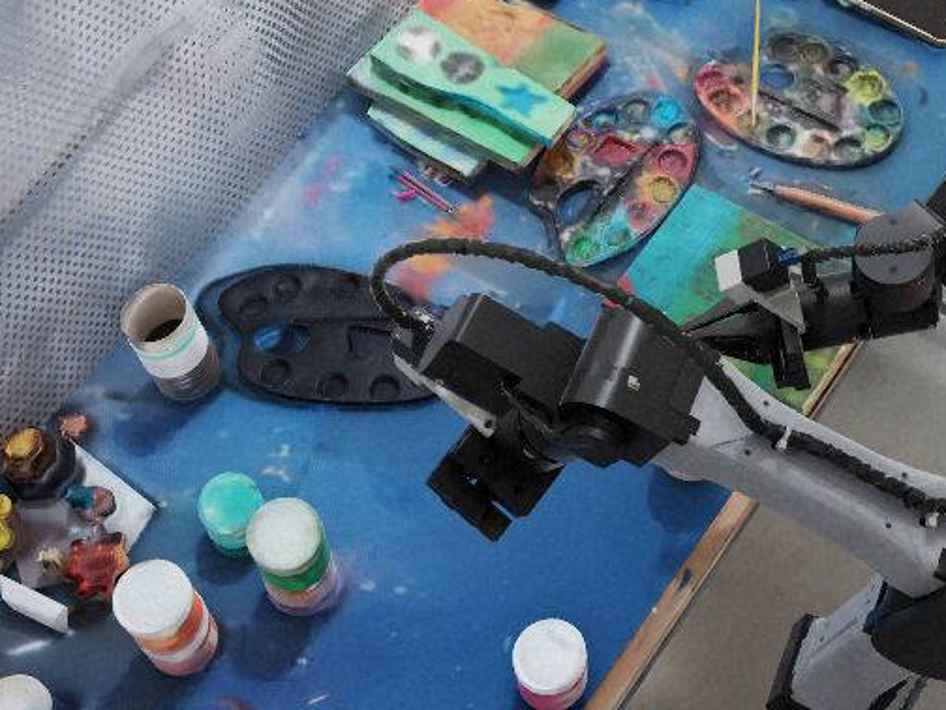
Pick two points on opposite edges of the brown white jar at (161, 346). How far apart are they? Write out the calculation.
Actual span ≈ 6.2 cm
Endpoints: (140, 359), (201, 325)
Apparent span = sqrt((201 - 140)^2 + (359 - 325)^2) = 70 px
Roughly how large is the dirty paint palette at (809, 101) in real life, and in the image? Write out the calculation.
Actual span ≈ 20.7 cm
Endpoints: (711, 62), (899, 137)
Apparent span = sqrt((899 - 711)^2 + (137 - 62)^2) = 202 px
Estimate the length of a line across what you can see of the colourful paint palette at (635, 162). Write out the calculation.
Actual span ≈ 18.0 cm
Endpoints: (550, 214), (695, 127)
Apparent span = sqrt((695 - 550)^2 + (214 - 127)^2) = 169 px
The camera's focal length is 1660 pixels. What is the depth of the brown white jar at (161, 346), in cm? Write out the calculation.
Depth = focal length * actual span / apparent span = 1660 * 6.2 / 70 = 147.0 cm
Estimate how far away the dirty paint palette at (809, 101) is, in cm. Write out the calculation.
Depth = focal length * actual span / apparent span = 1660 * 20.7 / 202 = 170.1 cm
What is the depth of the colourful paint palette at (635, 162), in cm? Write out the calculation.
Depth = focal length * actual span / apparent span = 1660 * 18.0 / 169 = 176.8 cm
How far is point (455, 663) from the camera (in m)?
1.42
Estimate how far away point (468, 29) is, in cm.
175.7
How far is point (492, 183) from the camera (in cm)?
169.3
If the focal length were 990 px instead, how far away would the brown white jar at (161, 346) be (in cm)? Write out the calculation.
Depth = focal length * actual span / apparent span = 990 * 6.2 / 70 = 87.7 cm
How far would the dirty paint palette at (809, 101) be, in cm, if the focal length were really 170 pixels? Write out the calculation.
Depth = focal length * actual span / apparent span = 170 * 20.7 / 202 = 17.4 cm
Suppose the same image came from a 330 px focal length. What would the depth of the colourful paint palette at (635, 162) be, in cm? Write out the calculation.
Depth = focal length * actual span / apparent span = 330 * 18.0 / 169 = 35.1 cm
